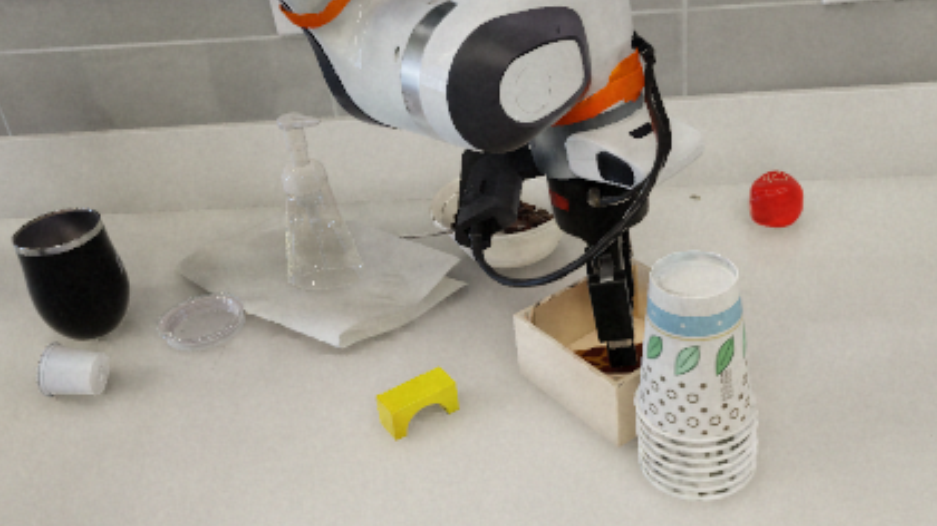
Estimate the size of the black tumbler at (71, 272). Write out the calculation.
Real size ≈ 13.2 cm
Endpoints: (44, 214), (102, 336)
Size in the image = √((102 - 44)² + (336 - 214)²) = 135 px
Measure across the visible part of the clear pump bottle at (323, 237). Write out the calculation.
Real size ≈ 6.5 cm
Endpoints: (285, 245), (350, 232)
Size in the image = √((350 - 285)² + (245 - 232)²) = 66 px
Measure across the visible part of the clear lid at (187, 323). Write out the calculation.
Real size ≈ 8.2 cm
Endpoints: (156, 329), (242, 315)
Size in the image = √((242 - 156)² + (329 - 315)²) = 87 px
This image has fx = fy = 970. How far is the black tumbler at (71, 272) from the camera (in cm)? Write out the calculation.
Depth = focal length × real size / size in the image = 970 × 13.2 / 135 = 94.8 cm
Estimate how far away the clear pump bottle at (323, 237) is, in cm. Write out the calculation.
Depth = focal length × real size / size in the image = 970 × 6.5 / 66 = 95.5 cm
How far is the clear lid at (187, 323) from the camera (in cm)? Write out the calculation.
Depth = focal length × real size / size in the image = 970 × 8.2 / 87 = 91.4 cm
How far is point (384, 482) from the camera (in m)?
0.76
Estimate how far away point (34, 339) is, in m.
0.97
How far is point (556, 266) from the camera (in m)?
1.00
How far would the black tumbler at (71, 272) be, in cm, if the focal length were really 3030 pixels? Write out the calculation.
Depth = focal length × real size / size in the image = 3030 × 13.2 / 135 = 296.3 cm
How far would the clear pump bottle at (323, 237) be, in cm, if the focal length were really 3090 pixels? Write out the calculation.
Depth = focal length × real size / size in the image = 3090 × 6.5 / 66 = 304.3 cm
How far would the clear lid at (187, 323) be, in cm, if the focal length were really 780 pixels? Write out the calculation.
Depth = focal length × real size / size in the image = 780 × 8.2 / 87 = 73.5 cm
